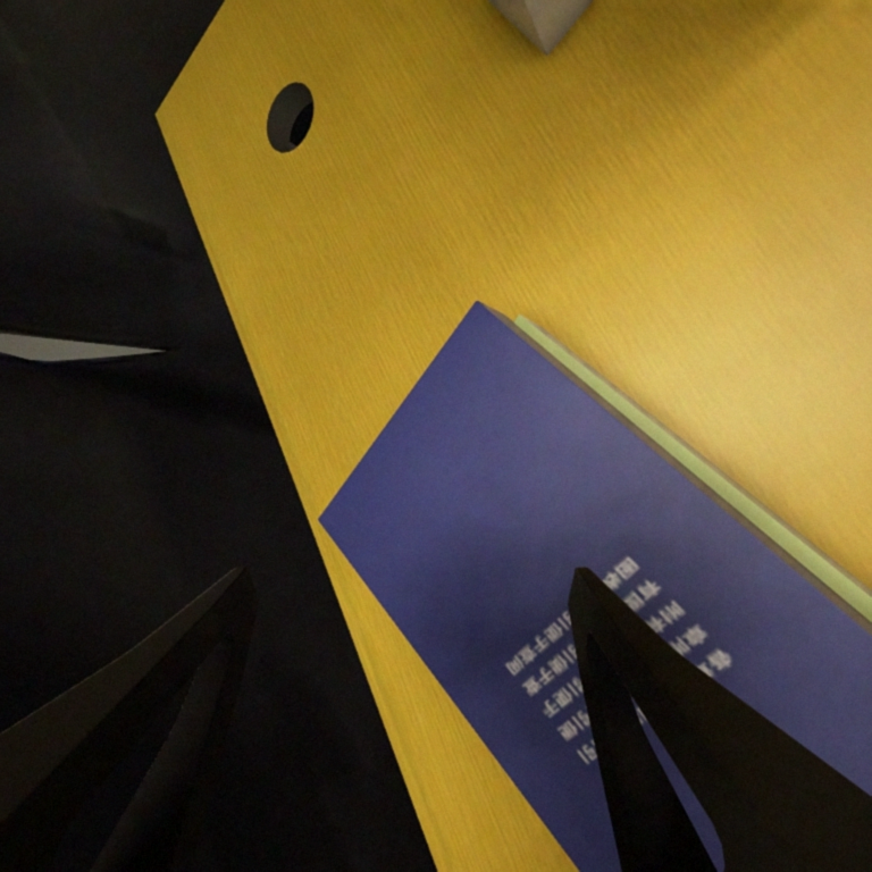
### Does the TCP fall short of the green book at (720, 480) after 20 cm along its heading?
No.

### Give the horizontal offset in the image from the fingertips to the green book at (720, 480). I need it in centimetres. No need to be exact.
Right by 13 cm.

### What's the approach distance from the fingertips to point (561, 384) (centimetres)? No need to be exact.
10 cm.

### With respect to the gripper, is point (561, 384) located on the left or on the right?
Right.

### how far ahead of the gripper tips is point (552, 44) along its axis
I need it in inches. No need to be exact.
10 in.

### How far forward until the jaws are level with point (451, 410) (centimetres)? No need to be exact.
12 cm.

